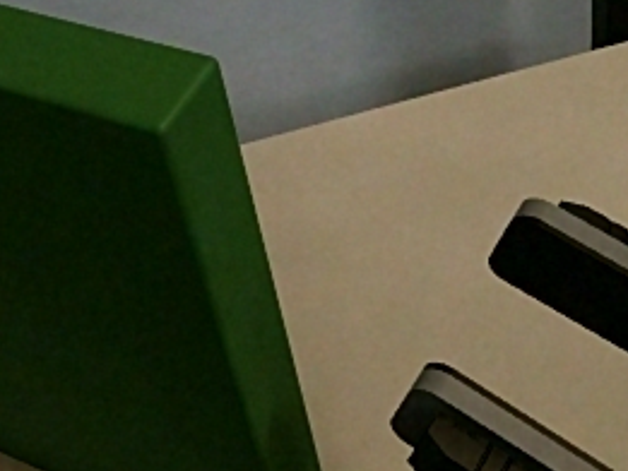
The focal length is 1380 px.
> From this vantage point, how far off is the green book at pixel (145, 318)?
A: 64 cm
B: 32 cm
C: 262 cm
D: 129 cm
B
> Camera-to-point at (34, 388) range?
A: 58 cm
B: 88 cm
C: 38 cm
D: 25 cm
C
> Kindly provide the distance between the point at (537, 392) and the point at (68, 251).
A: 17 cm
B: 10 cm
A
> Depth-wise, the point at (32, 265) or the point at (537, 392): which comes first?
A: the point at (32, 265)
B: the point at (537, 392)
A
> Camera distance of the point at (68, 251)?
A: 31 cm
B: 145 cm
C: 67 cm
A
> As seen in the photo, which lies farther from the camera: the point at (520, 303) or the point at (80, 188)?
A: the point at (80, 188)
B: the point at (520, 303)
B
